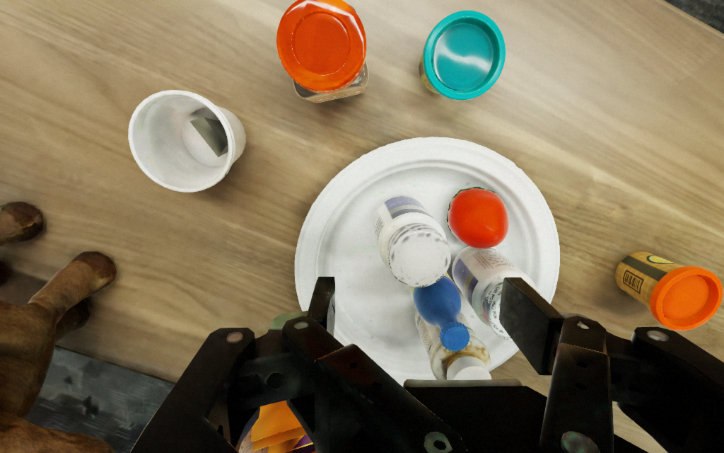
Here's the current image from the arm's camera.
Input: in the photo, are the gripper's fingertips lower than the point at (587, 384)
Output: no
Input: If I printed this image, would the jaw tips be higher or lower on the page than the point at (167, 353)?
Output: higher
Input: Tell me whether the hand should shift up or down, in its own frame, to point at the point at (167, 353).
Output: down
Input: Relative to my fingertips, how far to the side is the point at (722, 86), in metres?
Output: 0.261 metres to the right
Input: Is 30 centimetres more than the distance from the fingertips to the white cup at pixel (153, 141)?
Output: yes
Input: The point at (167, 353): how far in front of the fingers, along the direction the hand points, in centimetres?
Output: roughly 15.1 centimetres
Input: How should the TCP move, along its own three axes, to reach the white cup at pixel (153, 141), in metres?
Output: 0.158 metres to the left, 0.058 metres up, 0.105 metres forward
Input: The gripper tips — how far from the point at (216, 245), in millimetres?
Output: roughly 209 millimetres
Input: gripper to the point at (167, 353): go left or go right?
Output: left
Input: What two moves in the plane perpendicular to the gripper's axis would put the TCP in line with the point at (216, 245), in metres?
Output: 0.142 metres to the left, 0.030 metres down
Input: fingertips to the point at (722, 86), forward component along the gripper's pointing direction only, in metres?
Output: roughly 0.152 metres
